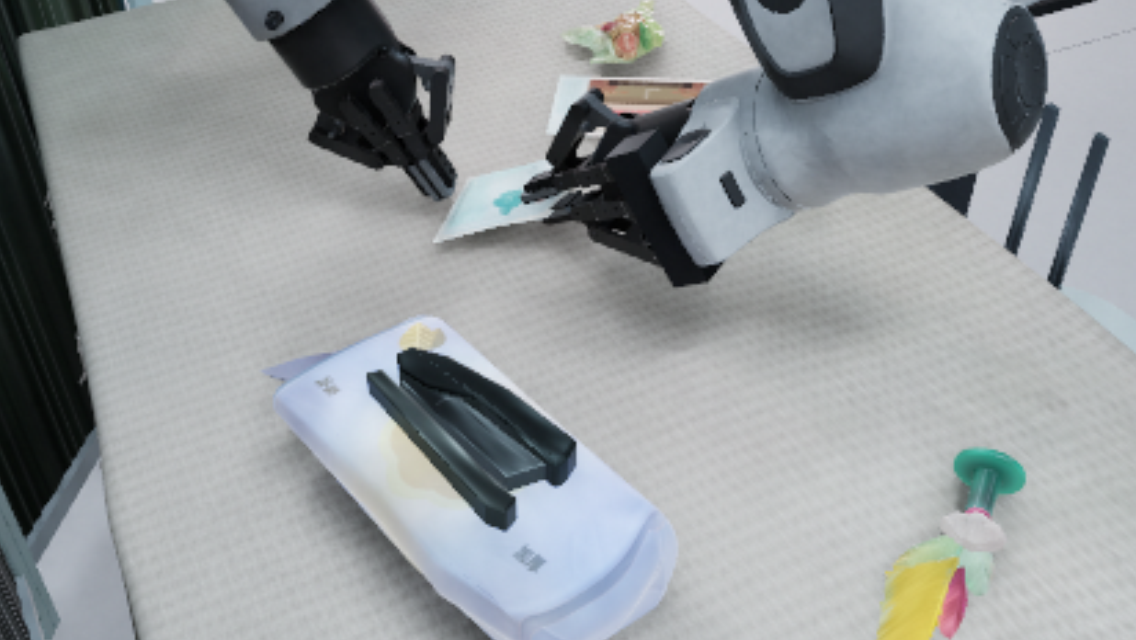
Prompt: Test: the black stapler width greater than 3 cm?
Response: Yes.

Prompt: Length of the straight line joining the pale purple tissue pack located at 541,613 and the yellow feather shuttlecock toy located at 911,611? Use cm. Digits only.
Response: 20.0

Prompt: camera to the yellow feather shuttlecock toy located at 911,611 distance pls
Use cm. Digits only.
Response: 59.9

